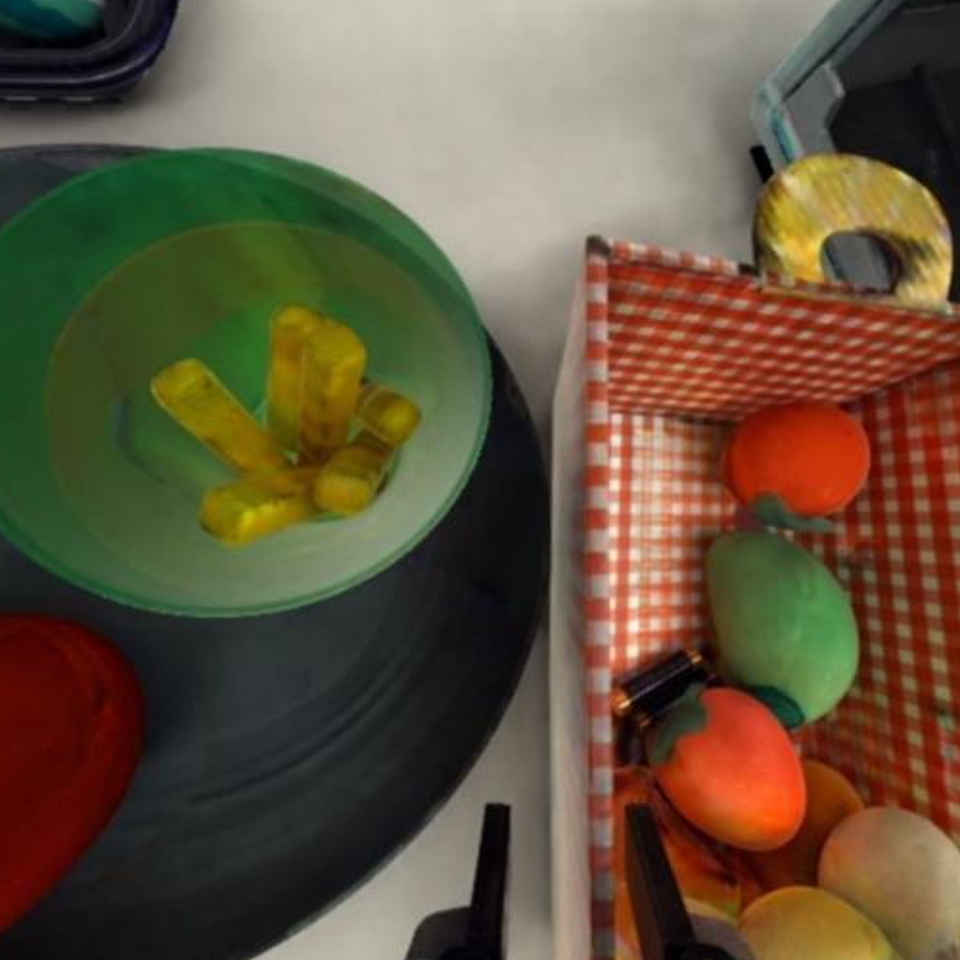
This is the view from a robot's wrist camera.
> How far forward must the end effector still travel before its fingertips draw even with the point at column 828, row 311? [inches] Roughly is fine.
About 1 inch.
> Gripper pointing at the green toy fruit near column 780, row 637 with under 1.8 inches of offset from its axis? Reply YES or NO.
NO.
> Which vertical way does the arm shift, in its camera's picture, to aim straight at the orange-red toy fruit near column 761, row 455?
Up.
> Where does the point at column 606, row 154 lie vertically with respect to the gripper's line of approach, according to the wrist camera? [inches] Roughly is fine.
10 inches up.
